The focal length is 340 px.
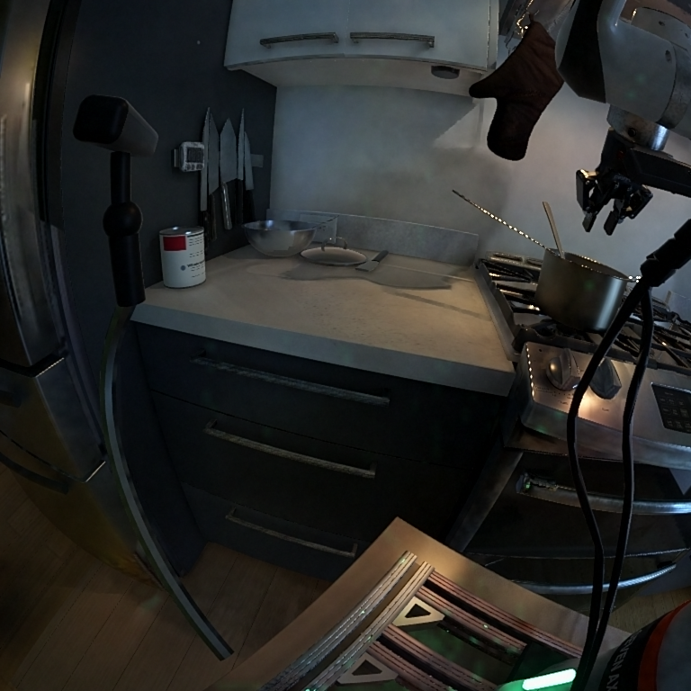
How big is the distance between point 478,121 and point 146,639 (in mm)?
1822

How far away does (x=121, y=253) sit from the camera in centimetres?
22.6

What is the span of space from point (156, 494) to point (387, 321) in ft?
2.302

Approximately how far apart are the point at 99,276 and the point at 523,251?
3.548 feet

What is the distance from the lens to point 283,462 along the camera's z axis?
25.08 inches

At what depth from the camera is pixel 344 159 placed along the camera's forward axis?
0.933m

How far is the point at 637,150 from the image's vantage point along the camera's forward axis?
9.21 inches

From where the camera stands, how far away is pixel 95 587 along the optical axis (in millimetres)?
712

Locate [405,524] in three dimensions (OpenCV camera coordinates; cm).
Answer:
(7.5, 22.3, 38.0)

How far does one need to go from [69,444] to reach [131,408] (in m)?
0.167

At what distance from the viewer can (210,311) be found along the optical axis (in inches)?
20.36

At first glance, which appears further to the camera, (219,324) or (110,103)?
(219,324)

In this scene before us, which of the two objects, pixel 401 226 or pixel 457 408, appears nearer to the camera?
pixel 457 408

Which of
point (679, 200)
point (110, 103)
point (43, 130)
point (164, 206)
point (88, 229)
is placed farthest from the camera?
point (679, 200)

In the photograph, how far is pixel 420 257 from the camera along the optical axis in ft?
3.256

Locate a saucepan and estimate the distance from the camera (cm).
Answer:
[578, 282], 45.0 cm

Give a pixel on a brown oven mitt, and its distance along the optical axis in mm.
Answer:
[509,137], 501 mm

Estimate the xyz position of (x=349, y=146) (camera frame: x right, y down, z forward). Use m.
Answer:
(0.012, -0.603, 0.910)

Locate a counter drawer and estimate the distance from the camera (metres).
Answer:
[396, 489], 0.598 metres

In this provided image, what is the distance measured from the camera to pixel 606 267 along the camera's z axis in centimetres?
51.7
